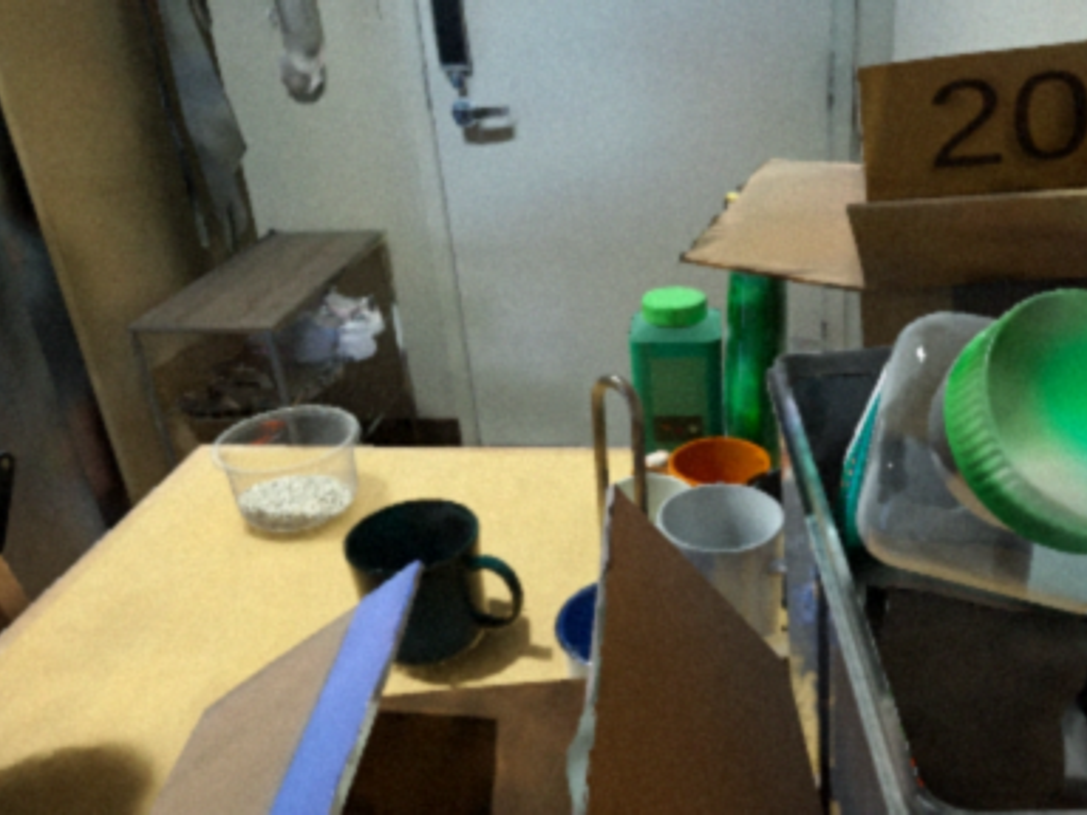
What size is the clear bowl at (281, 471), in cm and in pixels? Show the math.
Physical size: about 12.7 cm
Opposite edges: (215, 468), (355, 468)
Size in pixels = 355 - 215 = 140 px
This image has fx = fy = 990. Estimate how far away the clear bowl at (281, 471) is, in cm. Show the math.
Depth = focal length * physical size / size in pixels = 990 * 12.7 / 140 = 89.8 cm
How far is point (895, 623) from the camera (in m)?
0.275
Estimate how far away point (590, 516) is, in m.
0.949
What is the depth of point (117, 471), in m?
2.002
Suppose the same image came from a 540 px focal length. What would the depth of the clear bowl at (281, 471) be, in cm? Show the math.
Depth = focal length * physical size / size in pixels = 540 * 12.7 / 140 = 49.0 cm
